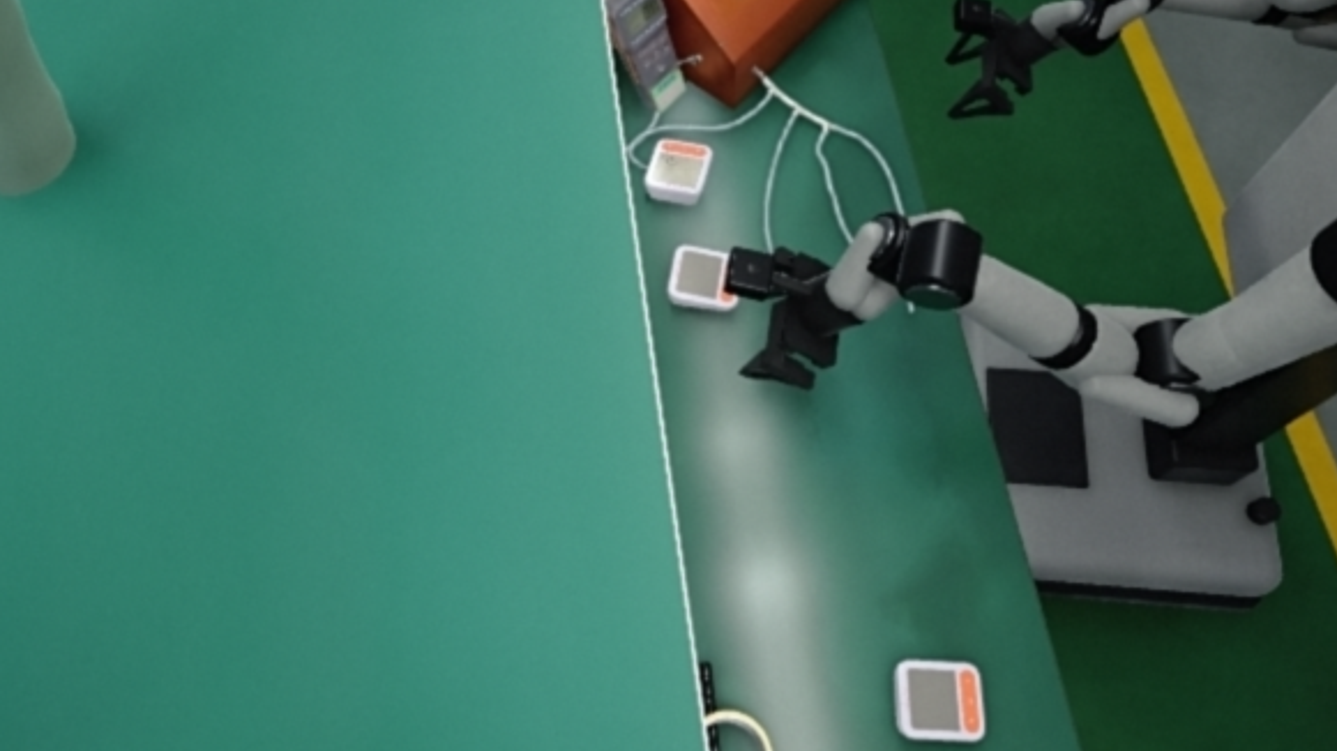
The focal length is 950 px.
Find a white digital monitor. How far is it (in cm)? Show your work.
Location: (665, 178)
Edges: (648, 165), (705, 177)
Apparent size = sqrt((705 - 648)^2 + (177 - 165)^2) = 58 px
Physical size: about 7.0 cm
Distance = focal length * physical size / apparent size = 950 * 7.0 / 58 = 114.7 cm
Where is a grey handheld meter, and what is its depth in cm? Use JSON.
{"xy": [639, 3], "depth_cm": 110.2}
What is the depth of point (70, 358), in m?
0.470
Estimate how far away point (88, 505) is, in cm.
43.9
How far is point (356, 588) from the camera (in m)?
0.416
